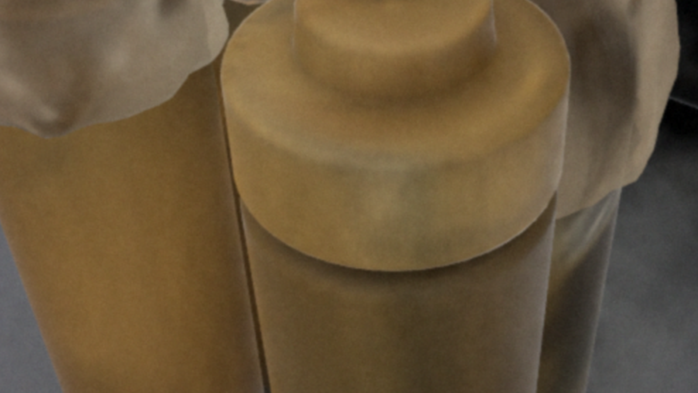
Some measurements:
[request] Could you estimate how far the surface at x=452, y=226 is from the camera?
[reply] 6.1 inches
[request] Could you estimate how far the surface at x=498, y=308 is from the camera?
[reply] 6.8 inches
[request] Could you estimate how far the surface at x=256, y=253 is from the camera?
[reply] 7.1 inches
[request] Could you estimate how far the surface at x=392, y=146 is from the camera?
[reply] 5.9 inches
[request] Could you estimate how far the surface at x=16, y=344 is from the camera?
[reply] 14.2 inches
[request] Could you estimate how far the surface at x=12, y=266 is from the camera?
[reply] 15.3 inches
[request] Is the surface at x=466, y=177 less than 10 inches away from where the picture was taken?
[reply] Yes
